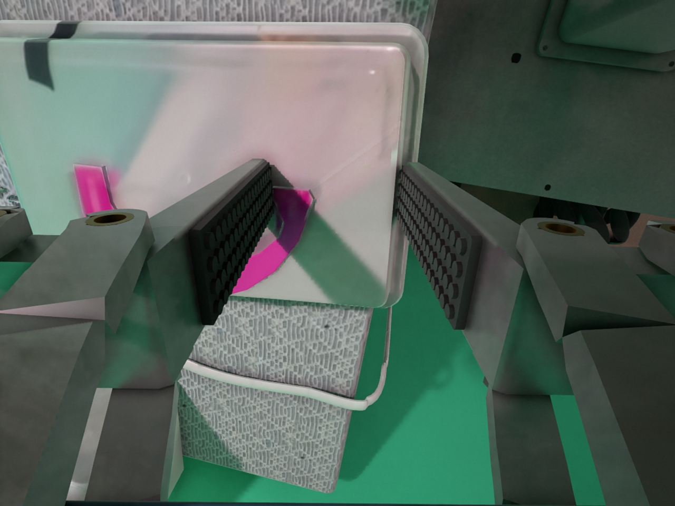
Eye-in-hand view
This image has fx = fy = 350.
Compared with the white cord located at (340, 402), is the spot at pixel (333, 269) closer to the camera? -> Yep
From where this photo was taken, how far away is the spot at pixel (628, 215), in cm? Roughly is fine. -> 70 cm
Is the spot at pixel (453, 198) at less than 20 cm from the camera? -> Yep
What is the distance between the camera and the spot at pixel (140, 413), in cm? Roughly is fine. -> 5 cm
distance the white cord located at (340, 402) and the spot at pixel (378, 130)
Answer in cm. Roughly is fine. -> 16 cm
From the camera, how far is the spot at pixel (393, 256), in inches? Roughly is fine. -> 6 in
